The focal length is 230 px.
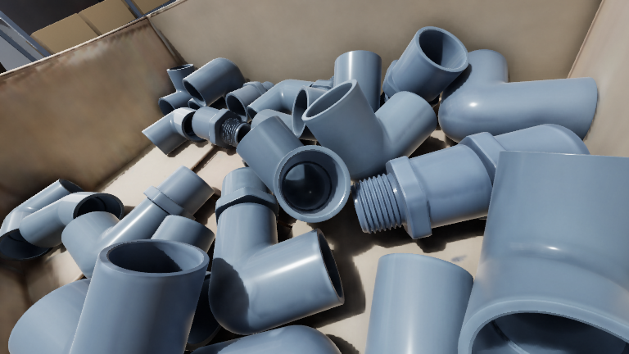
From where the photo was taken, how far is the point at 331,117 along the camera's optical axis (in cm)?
8.2

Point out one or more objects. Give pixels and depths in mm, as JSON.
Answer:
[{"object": "blue-gray pipe elbow", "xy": [312, 168], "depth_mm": 113}, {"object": "gray threaded adapter", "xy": [217, 123], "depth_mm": 165}, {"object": "blue-gray threaded adapter", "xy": [419, 179], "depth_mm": 73}]

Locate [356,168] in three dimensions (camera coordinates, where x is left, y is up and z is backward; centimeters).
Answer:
(-1.7, 0.4, -9.4)

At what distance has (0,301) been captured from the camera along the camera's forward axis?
0.118 metres

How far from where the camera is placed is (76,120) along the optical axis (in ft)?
0.629

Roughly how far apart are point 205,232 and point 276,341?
0.228ft

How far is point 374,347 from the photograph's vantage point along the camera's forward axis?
2.15 inches

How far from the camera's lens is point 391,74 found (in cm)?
11.3

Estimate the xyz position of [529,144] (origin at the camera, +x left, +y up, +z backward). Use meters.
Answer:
(-0.065, 0.010, -0.069)

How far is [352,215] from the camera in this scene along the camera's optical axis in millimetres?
105

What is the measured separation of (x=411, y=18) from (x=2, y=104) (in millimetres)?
273

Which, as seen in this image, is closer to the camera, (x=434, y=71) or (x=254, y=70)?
(x=434, y=71)

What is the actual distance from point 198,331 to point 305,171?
8.1cm

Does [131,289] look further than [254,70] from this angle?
No

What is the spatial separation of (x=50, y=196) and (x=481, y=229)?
27.0 cm

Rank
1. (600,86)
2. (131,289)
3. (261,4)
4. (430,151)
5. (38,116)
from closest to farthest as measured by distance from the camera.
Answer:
1. (131,289)
2. (600,86)
3. (430,151)
4. (261,4)
5. (38,116)

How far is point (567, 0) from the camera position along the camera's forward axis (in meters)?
0.085

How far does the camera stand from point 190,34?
0.206 m
